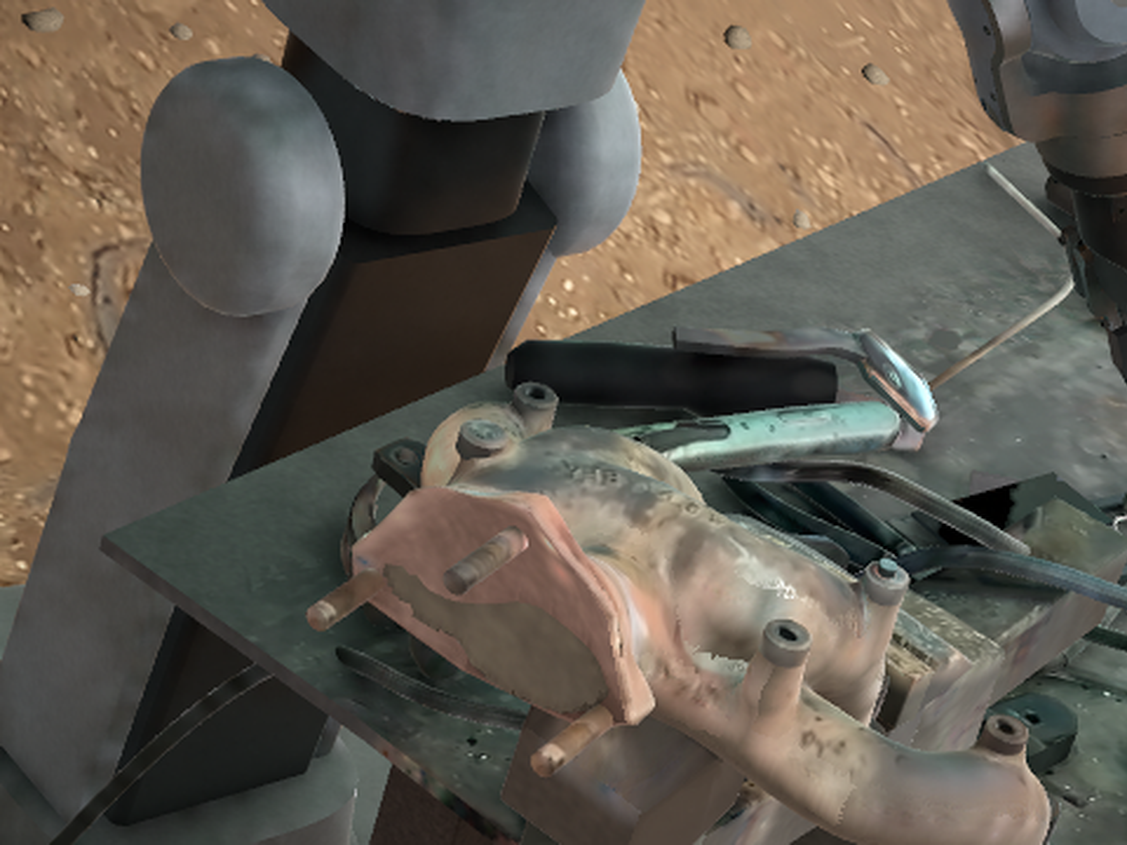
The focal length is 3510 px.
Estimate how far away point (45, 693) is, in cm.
222.1
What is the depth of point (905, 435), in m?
1.976
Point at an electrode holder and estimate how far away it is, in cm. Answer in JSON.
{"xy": [719, 390], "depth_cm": 192.2}
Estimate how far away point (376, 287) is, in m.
1.976
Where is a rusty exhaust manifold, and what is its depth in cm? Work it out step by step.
Location: (696, 611)
Endpoints: (397, 506), (1050, 837)
Span in the image = √((1050 - 397)² + (837 - 506)²) = 732 px
Actual span ≈ 27.1 cm
Depth = focal length × actual span / span in the image = 3510 × 27.1 / 732 = 129.9 cm
